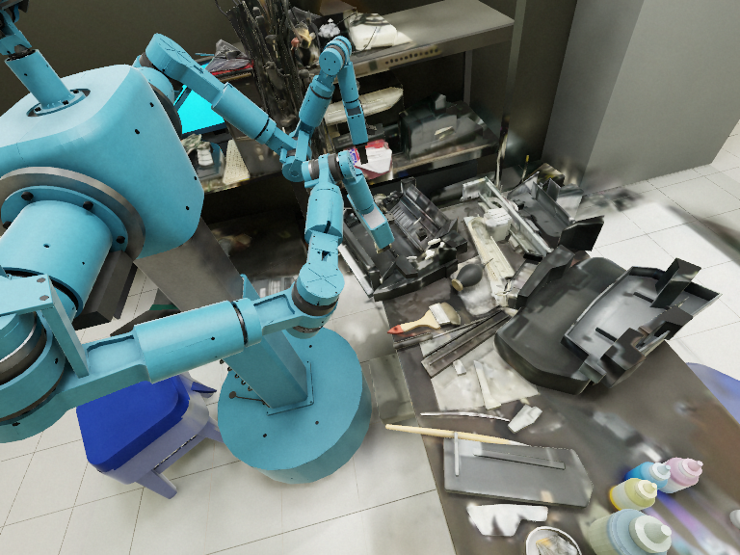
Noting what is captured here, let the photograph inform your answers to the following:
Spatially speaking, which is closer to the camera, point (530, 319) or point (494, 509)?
point (494, 509)

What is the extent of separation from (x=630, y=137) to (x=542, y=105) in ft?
1.741

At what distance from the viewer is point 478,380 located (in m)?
0.788

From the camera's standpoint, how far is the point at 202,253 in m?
0.744

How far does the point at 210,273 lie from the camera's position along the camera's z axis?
0.764 m

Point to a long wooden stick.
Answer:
(488,439)

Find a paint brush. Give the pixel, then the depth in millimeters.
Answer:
(433,315), 908 millimeters

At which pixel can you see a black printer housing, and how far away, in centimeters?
(535, 356), 73.7 centimeters

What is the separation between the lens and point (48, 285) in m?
0.337

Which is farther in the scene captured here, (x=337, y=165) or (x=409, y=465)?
(x=409, y=465)

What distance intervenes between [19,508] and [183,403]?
3.313 ft

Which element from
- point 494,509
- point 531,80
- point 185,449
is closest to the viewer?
point 494,509

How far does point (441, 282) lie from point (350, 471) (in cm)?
88.0

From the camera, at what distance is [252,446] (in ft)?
3.975

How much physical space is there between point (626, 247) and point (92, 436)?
2471 mm

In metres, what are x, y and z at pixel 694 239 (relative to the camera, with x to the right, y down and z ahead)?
(1.674, -0.196, 1.830)

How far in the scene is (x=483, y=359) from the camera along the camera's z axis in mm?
822

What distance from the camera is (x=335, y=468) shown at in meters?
1.313

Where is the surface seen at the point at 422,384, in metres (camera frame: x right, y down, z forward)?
(0.120, 0.245, 0.808)

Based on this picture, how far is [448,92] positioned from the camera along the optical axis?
2.010 metres
